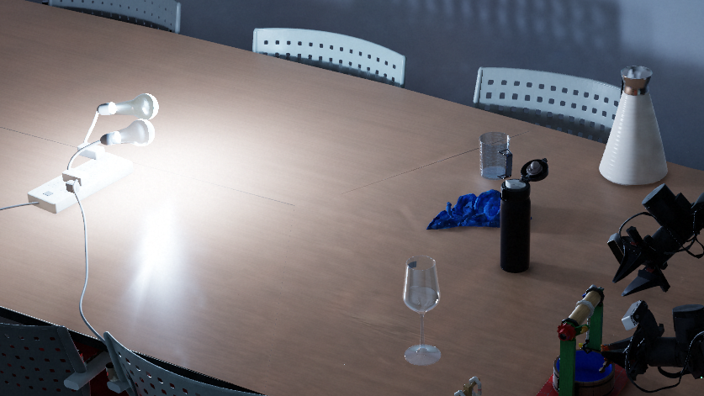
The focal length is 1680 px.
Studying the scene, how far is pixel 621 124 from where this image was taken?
13.288ft

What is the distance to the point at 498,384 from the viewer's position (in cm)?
337.3

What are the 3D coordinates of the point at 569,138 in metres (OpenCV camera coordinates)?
(0.556, -0.153, 4.324)

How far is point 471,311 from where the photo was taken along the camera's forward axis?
3616 mm

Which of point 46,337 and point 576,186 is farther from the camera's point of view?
point 576,186

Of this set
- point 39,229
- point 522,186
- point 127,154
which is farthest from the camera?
point 127,154

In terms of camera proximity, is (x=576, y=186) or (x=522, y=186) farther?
(x=576, y=186)

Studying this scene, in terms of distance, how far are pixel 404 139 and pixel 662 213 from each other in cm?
112.9

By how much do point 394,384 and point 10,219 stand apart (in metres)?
1.172

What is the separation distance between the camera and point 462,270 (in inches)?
148.32

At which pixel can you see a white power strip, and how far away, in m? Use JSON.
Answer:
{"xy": [103, 174], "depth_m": 4.174}

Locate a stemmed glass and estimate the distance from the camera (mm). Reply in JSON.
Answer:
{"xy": [420, 266], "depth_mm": 3408}

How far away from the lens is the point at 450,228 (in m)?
3.936

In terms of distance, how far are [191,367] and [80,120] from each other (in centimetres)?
126.3

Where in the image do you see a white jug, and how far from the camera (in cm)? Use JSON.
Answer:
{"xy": [635, 126], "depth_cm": 403.4}

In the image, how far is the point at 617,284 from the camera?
12.107ft

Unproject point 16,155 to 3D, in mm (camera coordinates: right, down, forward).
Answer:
(-869, -109, 4352)

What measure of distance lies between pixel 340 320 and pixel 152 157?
0.937m

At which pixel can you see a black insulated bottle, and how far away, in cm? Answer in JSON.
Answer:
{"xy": [510, 245], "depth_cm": 371.5}

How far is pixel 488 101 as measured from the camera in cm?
455.7

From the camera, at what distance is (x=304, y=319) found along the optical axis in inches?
142.24

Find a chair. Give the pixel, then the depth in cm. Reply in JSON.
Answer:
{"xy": [603, 91], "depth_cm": 443.3}
